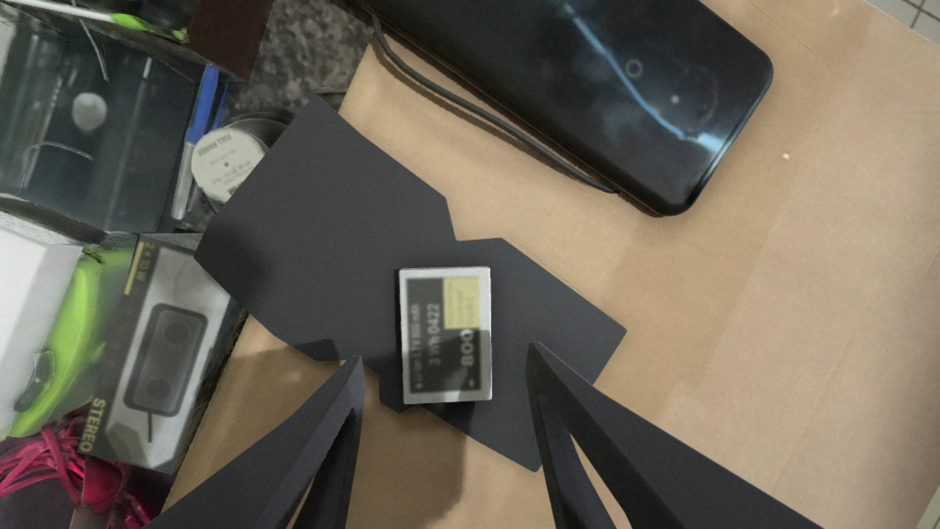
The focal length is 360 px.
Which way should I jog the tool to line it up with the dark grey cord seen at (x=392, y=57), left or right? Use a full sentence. Horizontally, the dark grey cord seen at (x=392, y=57) is offset from the gripper to the left.
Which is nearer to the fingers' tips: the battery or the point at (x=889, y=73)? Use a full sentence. Weighing the battery against the point at (x=889, y=73), the one closer to the hand is the battery.
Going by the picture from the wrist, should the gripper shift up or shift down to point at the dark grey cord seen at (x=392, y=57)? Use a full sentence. From the wrist cam's viewpoint, getting the tool on the dark grey cord seen at (x=392, y=57) means going up.
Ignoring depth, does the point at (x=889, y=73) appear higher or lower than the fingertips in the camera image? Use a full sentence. In the camera image, the point at (x=889, y=73) appears higher than the fingertips.
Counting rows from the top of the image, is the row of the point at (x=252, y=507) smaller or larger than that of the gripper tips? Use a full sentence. The row number is larger for the point at (x=252, y=507).
